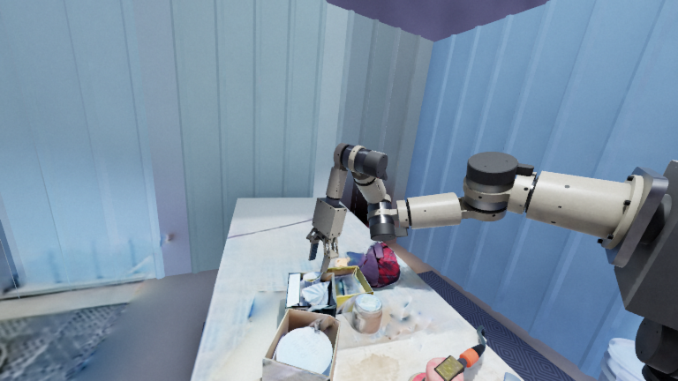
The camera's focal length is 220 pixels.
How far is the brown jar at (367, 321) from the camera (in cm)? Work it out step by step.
Real size ~ 8.2 cm
Edge pixels: (351, 317), (380, 325)
Apparent size = sqrt((380 - 351)**2 + (325 - 317)**2) = 30 px
Distance = focal length * real size / apparent size = 220 * 8.2 / 30 = 60.1 cm
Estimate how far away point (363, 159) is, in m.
0.485
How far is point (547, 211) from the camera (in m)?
0.483
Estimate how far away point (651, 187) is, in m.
0.363
